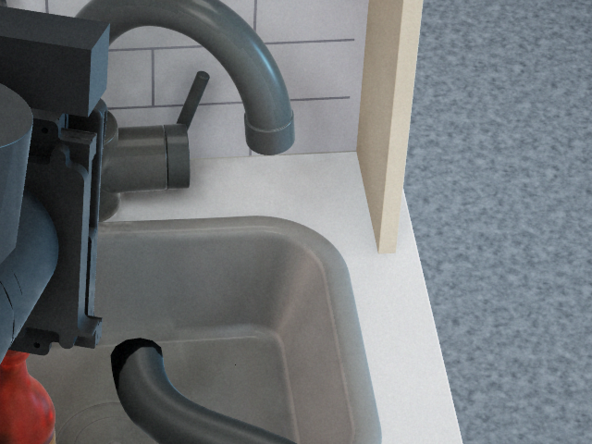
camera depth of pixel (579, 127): 2.02m
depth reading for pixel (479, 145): 2.00m
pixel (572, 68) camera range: 2.09m
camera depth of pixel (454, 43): 2.11m
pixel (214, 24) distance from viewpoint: 0.85m
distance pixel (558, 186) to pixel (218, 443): 1.55m
